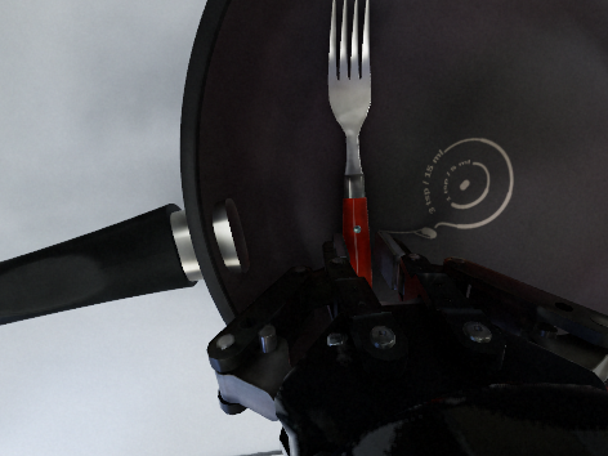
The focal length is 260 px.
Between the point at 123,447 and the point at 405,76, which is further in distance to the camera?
the point at 123,447

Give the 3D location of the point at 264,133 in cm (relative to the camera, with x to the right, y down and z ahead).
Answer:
(-2.3, -5.6, 15.3)

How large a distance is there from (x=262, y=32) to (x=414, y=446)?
6.29 inches

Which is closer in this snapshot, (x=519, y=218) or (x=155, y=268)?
(x=155, y=268)

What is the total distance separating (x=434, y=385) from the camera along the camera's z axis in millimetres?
63

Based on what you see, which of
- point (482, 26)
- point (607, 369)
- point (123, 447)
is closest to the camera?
point (607, 369)

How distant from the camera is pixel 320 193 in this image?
166 millimetres

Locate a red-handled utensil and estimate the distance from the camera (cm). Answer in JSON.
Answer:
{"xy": [345, 106], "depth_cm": 15.5}

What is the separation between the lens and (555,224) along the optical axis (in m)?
0.166

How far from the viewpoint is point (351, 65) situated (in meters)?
0.152

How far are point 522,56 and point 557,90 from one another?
31 millimetres

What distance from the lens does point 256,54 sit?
131 millimetres

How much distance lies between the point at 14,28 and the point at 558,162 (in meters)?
0.344

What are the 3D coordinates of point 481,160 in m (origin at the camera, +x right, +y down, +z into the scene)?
(0.115, -0.044, 0.161)

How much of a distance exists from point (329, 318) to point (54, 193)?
0.199 m

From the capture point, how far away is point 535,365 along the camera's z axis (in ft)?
0.218

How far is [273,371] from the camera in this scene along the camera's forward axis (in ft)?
0.253

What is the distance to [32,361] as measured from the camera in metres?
0.194
